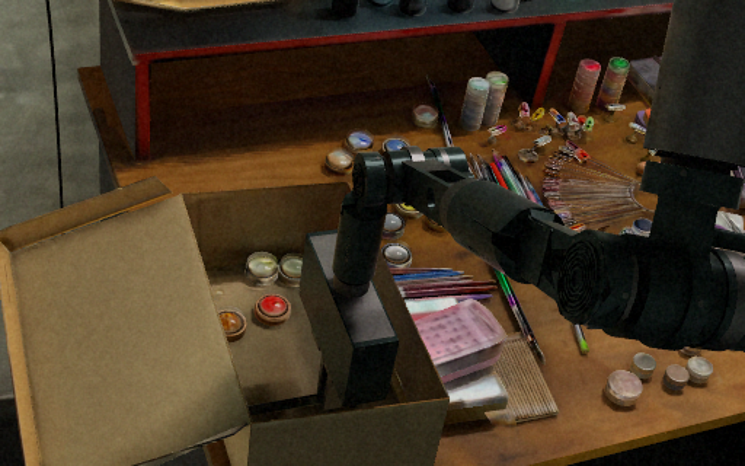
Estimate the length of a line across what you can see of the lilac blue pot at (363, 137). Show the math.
Actual span ≈ 3.7 cm
Opposite edges: (346, 139), (373, 139)
Span in pixels = 373 - 346 = 27 px
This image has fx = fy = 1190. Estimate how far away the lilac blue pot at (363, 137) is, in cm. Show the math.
Depth = focal length × actual span / span in pixels = 1190 × 3.7 / 27 = 163.1 cm
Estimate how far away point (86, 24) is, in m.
1.612
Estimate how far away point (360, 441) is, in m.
1.113
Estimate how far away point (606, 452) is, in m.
1.250
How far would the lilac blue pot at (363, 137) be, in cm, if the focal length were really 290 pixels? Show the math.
Depth = focal length × actual span / span in pixels = 290 × 3.7 / 27 = 39.7 cm
